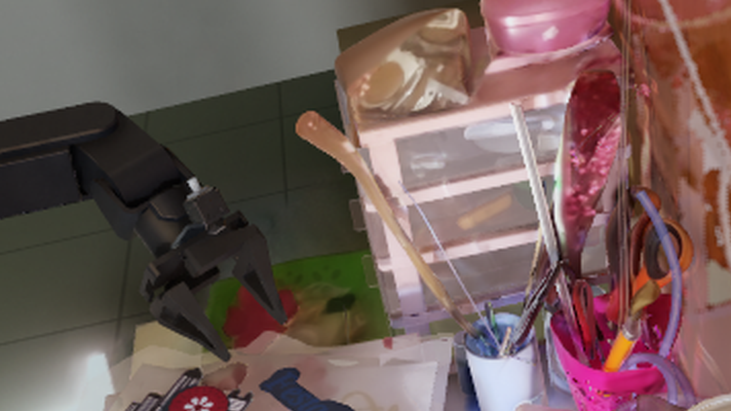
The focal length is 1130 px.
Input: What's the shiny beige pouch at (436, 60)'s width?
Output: 125 millimetres
